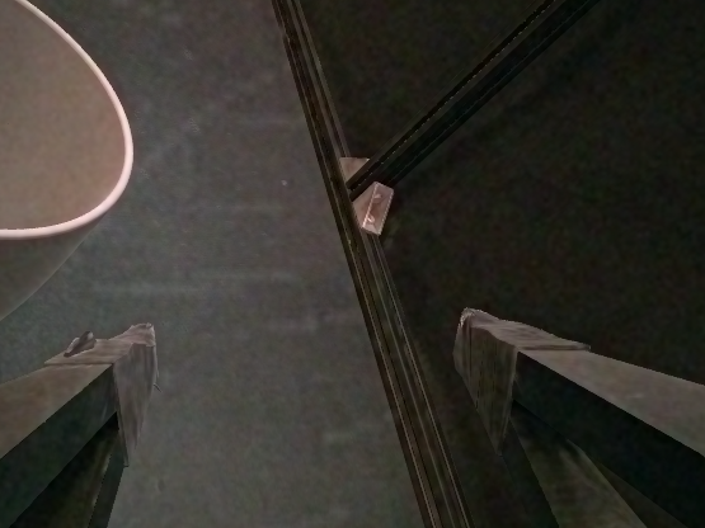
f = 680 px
camera depth of pixel [243, 51]:
58.9 centimeters
3D distance between pixel [127, 513] and pixel [337, 255]:
26.8 centimeters
pixel [595, 257] depth:
41.2 centimeters
farther target (pixel [61, 410], pixel [161, 408]):
Pixel [161, 408]
closest to lens, pixel [337, 255] or pixel [127, 513]:
Pixel [127, 513]
direct distance pixel [243, 51]–pixel [161, 408]:
37.9 centimeters
viewer distance to pixel [310, 526]:
33.0 centimeters
